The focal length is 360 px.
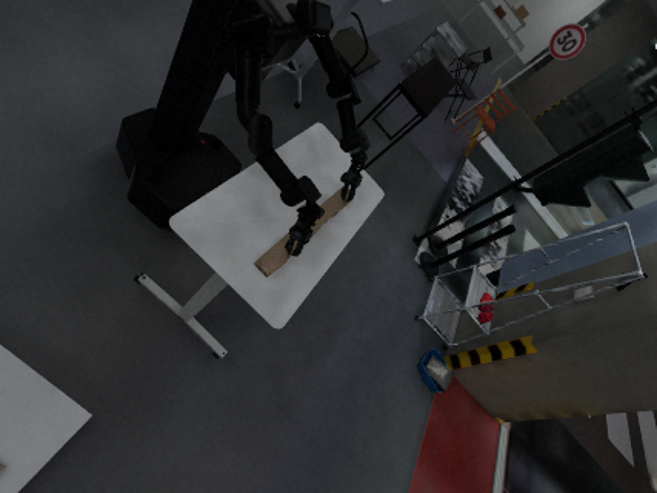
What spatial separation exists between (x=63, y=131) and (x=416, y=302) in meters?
2.812

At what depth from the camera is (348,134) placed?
1675mm

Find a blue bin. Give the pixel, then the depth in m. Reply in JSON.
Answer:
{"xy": [425, 379], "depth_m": 2.843}

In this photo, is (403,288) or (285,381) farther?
(403,288)

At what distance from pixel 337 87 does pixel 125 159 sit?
4.073ft

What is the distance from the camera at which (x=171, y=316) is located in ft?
6.374

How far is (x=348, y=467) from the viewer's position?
2.186 metres

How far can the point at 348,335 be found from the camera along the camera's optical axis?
8.577 feet

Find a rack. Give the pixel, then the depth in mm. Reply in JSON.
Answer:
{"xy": [440, 305], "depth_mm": 3295}

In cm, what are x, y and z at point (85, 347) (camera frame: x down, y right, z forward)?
(46.4, -111.6, 166.4)

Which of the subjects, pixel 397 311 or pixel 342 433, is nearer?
pixel 342 433

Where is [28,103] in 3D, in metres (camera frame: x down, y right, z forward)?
(-0.768, -1.620, 1.961)

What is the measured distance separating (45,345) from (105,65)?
178.6cm

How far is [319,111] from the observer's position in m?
3.570

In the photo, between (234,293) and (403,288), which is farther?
(403,288)

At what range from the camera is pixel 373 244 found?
3.214 m

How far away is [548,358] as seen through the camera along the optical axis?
2.548 m

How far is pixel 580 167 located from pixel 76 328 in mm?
3204

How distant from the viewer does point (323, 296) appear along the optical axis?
103.41 inches
